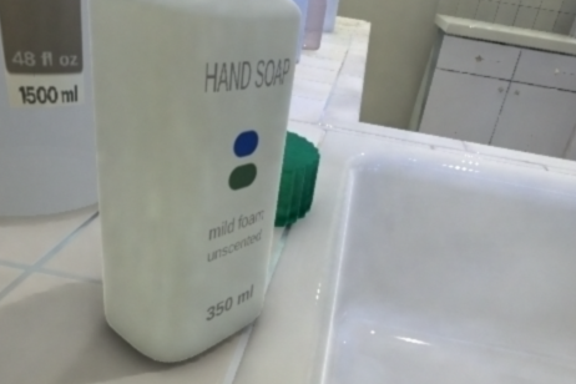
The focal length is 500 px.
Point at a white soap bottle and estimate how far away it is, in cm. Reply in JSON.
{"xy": [186, 119], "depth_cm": 14.9}
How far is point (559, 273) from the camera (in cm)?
50.1
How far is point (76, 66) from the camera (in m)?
0.25
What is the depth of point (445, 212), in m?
0.49
